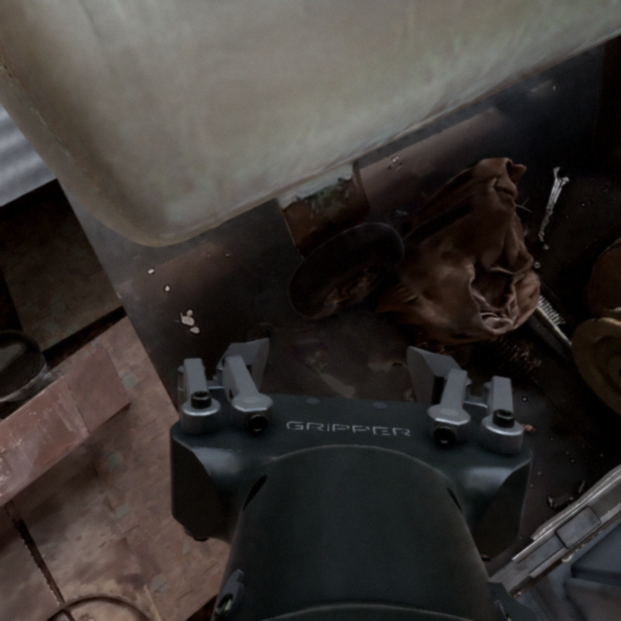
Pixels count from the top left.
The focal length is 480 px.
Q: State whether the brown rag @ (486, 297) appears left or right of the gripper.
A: right
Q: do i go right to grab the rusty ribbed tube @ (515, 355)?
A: yes
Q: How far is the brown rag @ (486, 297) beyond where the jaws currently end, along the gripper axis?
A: about 6.7 inches
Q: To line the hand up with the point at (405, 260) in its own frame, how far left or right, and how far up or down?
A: 2.5 inches right, 0.6 inches up
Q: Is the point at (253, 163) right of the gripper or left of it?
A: left
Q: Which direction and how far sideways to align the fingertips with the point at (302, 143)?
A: 0.8 inches left
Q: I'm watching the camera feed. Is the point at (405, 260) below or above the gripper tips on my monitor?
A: above
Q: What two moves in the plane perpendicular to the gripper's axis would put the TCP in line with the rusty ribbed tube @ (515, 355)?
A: 6.5 inches right, 2.8 inches down
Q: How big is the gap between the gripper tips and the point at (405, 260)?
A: about 7.9 inches
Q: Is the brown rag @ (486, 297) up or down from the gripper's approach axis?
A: down
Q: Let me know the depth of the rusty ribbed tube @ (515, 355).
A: about 17.0 inches
